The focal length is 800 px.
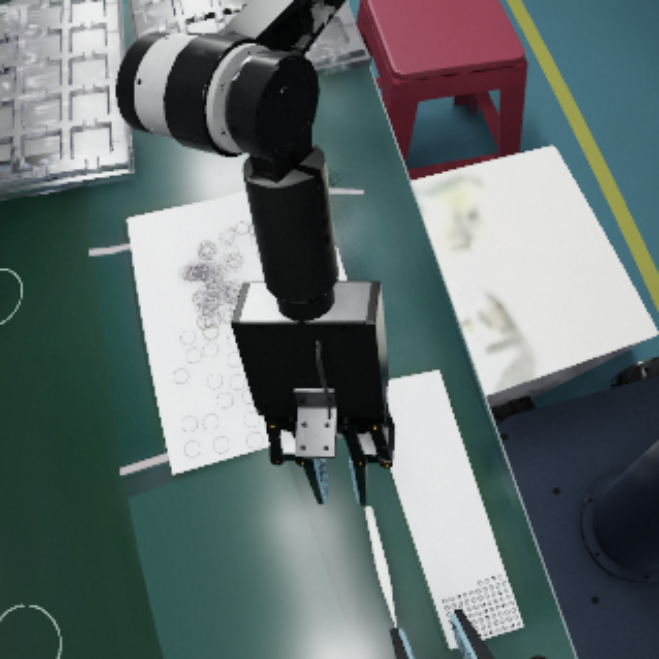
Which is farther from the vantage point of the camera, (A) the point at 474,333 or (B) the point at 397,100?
(B) the point at 397,100

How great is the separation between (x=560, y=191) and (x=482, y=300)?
270mm

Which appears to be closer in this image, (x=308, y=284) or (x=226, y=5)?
(x=308, y=284)

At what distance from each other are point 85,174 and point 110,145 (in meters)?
0.05

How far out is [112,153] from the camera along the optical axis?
0.92 meters

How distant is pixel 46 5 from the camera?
3.405ft

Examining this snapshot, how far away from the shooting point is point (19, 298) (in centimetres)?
87.1

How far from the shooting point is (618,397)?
4.227 ft

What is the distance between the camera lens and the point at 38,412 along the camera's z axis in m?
0.81

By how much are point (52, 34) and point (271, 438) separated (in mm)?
731

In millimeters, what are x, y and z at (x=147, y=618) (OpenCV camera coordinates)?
(-180, 268, 712)

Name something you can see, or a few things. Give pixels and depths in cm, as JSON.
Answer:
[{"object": "white paper sheet", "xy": [170, 300], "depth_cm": 85.7}]

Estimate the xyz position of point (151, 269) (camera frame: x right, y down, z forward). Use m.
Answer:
(-0.199, -0.067, 0.876)

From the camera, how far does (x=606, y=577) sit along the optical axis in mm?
1155

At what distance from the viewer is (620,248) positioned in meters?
1.73

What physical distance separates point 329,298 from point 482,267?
2.681ft

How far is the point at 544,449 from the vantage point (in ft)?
4.12

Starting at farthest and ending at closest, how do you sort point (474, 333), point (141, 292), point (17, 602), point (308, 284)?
point (474, 333) → point (141, 292) → point (17, 602) → point (308, 284)
